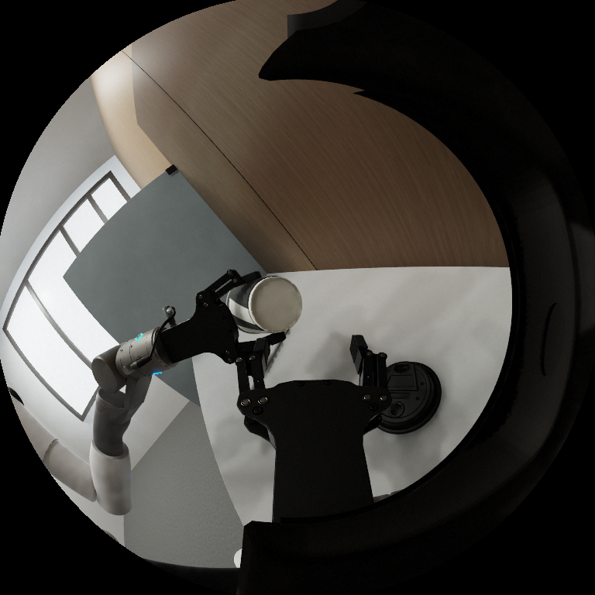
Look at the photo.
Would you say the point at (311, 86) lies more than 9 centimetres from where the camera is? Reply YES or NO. YES.
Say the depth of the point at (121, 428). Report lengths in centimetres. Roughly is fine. 20 centimetres.
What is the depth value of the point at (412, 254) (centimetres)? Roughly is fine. 33 centimetres.
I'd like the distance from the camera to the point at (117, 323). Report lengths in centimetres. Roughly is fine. 61 centimetres.
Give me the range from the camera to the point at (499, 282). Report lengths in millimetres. 193 millimetres.
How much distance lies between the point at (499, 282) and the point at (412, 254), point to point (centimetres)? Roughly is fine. 17 centimetres.
